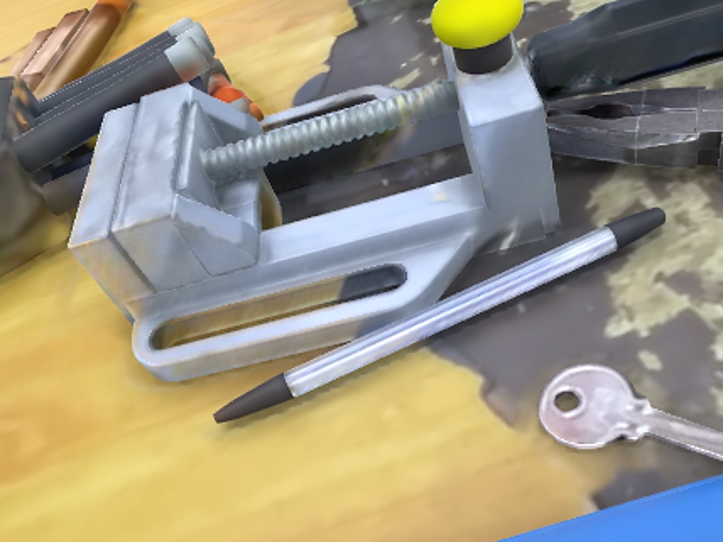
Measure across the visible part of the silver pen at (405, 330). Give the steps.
Real size ≈ 13.5 cm
Opposite edges: (214, 418), (665, 213)
Apparent size = √((665 − 214)² + (418 − 213)²) = 495 px
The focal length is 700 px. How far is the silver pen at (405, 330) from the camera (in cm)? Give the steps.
Depth = focal length × real size / apparent size = 700 × 13.5 / 495 = 19.1 cm
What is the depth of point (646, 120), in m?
0.203
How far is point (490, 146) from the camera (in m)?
0.181
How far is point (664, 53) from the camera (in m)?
0.189
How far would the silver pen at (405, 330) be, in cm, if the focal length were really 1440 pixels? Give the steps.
Depth = focal length × real size / apparent size = 1440 × 13.5 / 495 = 39.3 cm
